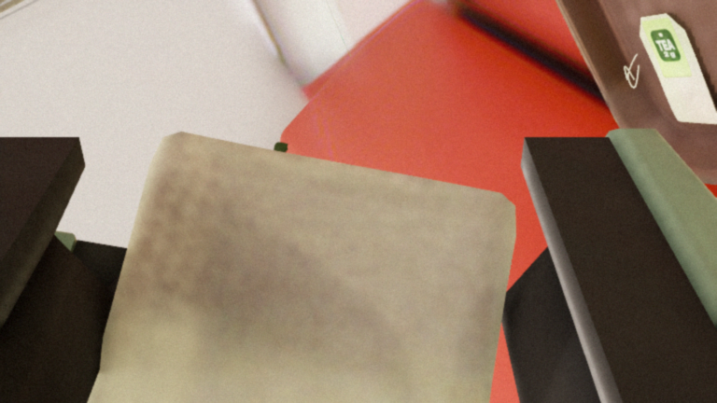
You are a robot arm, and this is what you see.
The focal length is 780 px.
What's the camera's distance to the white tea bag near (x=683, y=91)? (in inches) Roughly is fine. 16 inches.
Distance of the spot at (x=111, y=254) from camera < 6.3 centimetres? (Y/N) N.
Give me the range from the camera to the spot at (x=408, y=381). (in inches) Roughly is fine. 3 inches.
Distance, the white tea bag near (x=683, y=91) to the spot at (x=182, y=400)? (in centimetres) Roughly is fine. 38 centimetres.
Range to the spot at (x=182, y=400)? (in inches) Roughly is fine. 3 inches.
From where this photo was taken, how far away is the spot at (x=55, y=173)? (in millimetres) 64 millimetres.
